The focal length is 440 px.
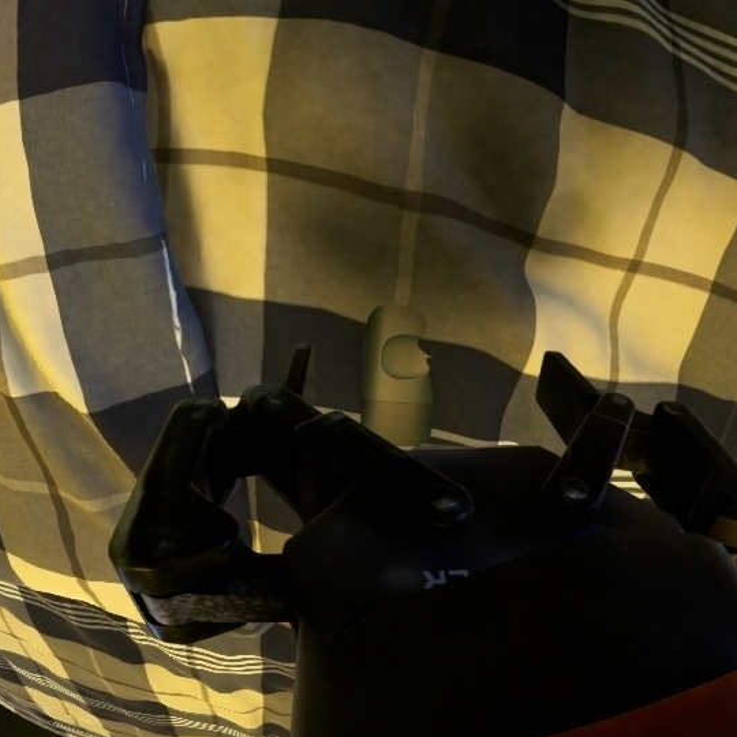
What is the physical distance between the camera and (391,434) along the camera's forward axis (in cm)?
26.5

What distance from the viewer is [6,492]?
0.728ft

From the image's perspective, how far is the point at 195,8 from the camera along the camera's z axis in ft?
0.50

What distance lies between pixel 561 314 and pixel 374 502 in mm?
193

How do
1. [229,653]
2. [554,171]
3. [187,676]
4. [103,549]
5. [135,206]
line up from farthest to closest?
[187,676], [229,653], [103,549], [554,171], [135,206]

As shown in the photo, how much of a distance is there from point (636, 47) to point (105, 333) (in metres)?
0.32

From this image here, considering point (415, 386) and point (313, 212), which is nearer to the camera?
point (313, 212)

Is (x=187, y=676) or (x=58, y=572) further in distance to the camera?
(x=187, y=676)

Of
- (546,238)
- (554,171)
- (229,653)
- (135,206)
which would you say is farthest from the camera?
(229,653)

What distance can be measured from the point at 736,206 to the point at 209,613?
0.34 metres

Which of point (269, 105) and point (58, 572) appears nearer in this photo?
point (269, 105)

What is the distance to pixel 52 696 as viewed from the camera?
1.615 feet

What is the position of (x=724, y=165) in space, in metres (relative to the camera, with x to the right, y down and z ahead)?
(0.228, -0.125, 0.194)

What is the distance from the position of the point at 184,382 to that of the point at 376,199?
13.6 centimetres

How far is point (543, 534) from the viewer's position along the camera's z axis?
0.239ft

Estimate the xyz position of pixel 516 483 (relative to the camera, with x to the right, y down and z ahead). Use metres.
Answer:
(0.031, 0.024, 0.087)

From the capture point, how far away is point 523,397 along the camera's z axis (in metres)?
0.25

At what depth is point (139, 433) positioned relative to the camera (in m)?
0.21

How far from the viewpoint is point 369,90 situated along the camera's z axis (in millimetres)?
172

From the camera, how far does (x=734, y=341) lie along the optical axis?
256mm

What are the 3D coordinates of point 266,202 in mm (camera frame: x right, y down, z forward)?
(-53, -87, 215)

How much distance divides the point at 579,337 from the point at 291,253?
0.17 metres

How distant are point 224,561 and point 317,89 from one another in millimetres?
191
